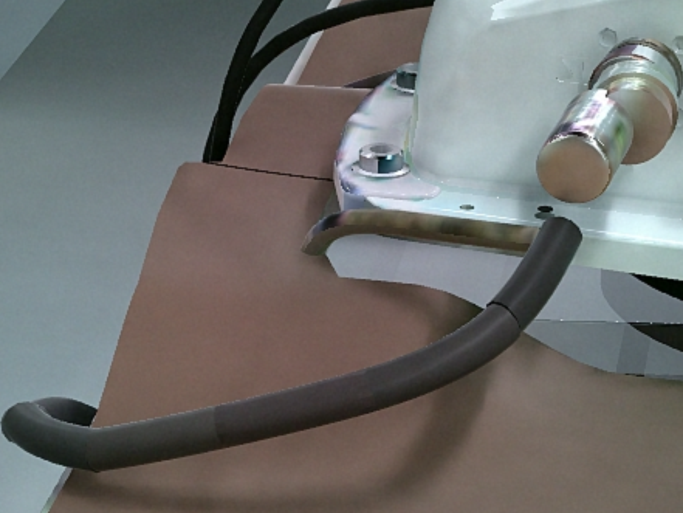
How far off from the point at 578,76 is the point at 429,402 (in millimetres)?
102

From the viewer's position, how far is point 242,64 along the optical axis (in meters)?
0.937

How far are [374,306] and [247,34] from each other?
0.137 m

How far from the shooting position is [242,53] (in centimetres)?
93.6

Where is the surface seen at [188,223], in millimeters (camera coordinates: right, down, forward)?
(-45, -10, 885)

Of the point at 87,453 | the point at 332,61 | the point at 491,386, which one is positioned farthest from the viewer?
the point at 332,61

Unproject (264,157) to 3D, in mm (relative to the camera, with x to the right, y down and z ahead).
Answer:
(-24, -31, 938)

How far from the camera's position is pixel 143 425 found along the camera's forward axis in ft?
2.470

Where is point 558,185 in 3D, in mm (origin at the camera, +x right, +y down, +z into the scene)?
(55, -18, 767)

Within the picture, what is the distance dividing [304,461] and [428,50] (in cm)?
14.2

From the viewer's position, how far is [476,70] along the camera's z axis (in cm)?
84.1

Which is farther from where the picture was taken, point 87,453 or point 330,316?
point 330,316

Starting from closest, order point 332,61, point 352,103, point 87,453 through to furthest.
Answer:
point 87,453 → point 352,103 → point 332,61

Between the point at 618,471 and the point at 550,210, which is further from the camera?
the point at 550,210

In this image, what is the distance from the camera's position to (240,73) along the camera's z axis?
938 mm

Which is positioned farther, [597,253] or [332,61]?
[332,61]

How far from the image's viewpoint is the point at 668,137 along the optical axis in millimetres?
786

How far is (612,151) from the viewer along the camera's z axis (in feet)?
2.508

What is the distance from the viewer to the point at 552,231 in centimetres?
76.5

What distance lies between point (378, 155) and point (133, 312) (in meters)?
0.086

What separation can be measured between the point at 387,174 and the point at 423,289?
4.0 centimetres

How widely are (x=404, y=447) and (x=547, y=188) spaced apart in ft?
0.258

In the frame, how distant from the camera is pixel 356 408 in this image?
737 mm
